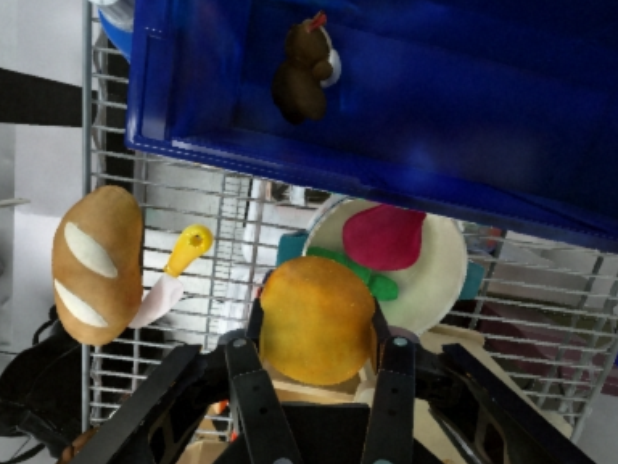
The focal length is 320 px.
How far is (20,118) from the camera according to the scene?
50.5 cm

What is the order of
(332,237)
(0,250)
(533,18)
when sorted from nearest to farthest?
(533,18)
(332,237)
(0,250)

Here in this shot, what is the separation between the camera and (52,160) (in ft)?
3.101

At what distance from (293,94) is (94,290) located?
207 mm

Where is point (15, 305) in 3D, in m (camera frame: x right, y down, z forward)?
(-1.007, 0.250, 1.067)

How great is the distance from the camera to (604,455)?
0.858 meters

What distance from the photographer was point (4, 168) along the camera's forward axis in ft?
3.097

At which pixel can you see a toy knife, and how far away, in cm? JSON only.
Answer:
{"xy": [166, 290], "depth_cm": 29.2}

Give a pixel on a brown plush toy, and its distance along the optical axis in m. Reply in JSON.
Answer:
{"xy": [301, 60], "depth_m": 0.220}

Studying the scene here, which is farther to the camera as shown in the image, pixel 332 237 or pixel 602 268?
pixel 602 268

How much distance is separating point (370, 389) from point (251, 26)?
0.888ft

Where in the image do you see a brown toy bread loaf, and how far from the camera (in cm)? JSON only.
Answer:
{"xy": [87, 245], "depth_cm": 22.8}

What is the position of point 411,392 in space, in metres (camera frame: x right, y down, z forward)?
(0.032, 0.050, 0.102)

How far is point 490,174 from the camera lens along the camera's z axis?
0.279m

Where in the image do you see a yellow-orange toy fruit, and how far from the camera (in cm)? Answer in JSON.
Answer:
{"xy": [321, 297], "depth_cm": 14.6}

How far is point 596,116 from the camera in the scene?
0.271m

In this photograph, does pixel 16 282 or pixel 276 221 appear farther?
pixel 16 282

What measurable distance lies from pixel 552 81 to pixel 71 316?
1.407 ft

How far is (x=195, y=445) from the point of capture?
0.345m

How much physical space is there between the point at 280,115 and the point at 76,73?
3.188 ft

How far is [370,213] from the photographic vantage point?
9.36 inches
